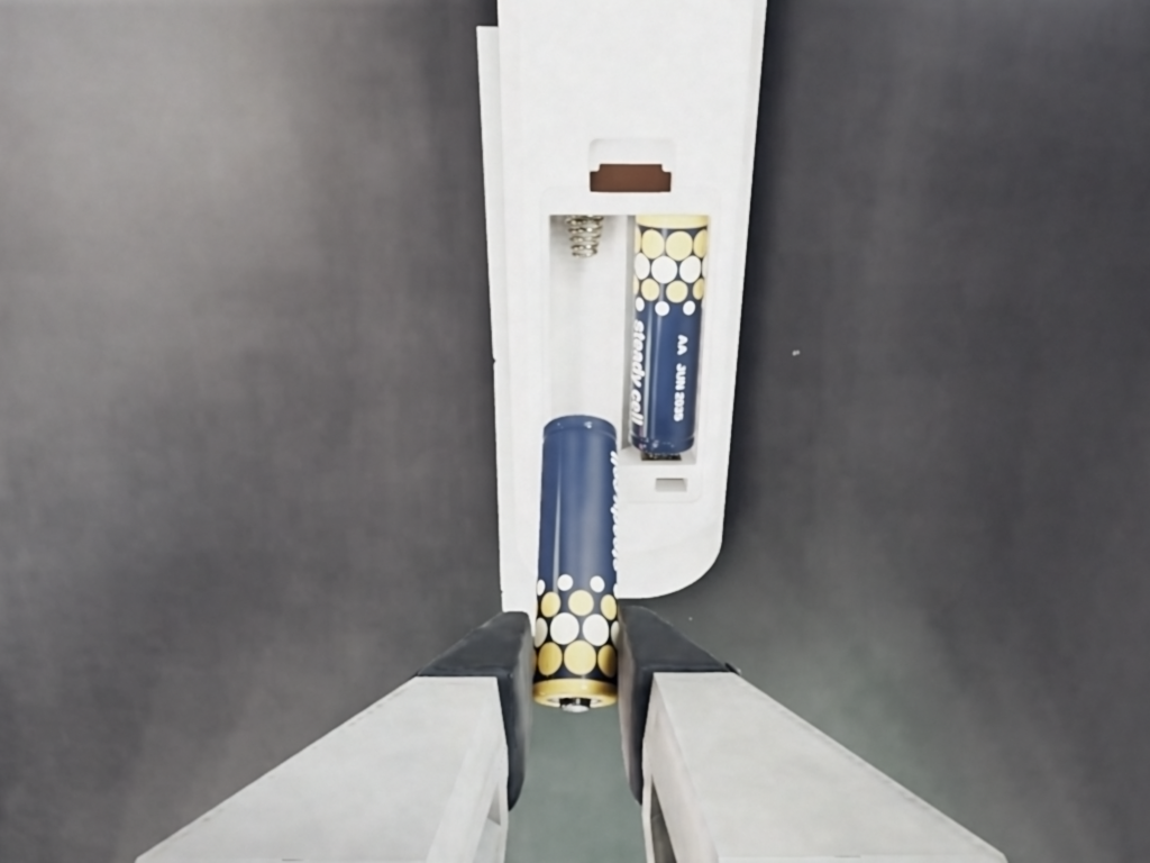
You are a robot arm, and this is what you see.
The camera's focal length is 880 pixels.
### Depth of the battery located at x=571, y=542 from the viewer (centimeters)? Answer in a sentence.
The camera is separated from the battery located at x=571, y=542 by 14.8cm.

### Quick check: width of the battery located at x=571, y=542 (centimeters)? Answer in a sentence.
The real width of the battery located at x=571, y=542 is roughly 1.4cm.

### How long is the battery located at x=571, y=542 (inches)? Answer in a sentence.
Measured end to end, the battery located at x=571, y=542 is approximately 2.0in.

